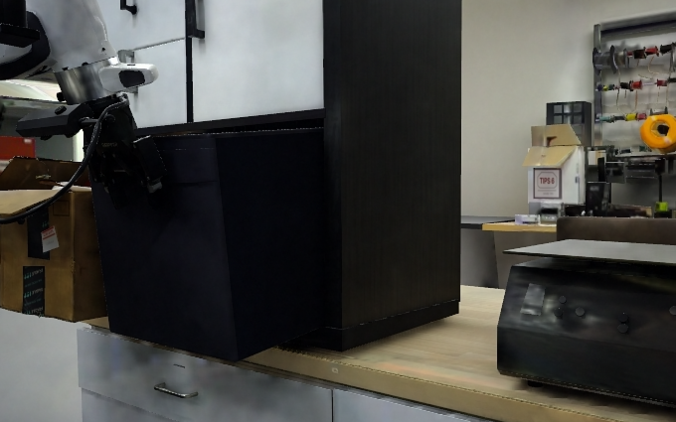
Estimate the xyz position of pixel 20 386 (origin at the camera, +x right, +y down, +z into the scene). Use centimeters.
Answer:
(-123.1, 68.2, 255.7)

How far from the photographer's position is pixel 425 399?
2.997ft

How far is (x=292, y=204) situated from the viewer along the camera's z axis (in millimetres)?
1000

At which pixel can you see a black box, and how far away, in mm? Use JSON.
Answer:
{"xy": [636, 256], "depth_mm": 802}

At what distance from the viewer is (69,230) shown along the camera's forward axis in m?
1.114

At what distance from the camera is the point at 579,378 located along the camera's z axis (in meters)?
0.799

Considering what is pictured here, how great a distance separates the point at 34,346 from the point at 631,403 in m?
2.390

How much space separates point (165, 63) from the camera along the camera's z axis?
131.2cm

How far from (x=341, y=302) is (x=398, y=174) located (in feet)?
0.855

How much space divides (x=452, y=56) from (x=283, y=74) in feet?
1.246

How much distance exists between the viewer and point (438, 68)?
1256 mm

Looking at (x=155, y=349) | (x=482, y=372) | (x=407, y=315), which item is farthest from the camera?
(x=155, y=349)

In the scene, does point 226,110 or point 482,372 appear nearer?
point 482,372

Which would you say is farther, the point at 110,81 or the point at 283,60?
the point at 283,60

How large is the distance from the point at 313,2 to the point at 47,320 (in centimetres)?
208.1

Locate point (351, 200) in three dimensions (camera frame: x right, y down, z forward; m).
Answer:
(0.022, -0.018, 1.052)

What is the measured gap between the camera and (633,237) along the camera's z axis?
7.797 ft

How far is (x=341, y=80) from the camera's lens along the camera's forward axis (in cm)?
102.5
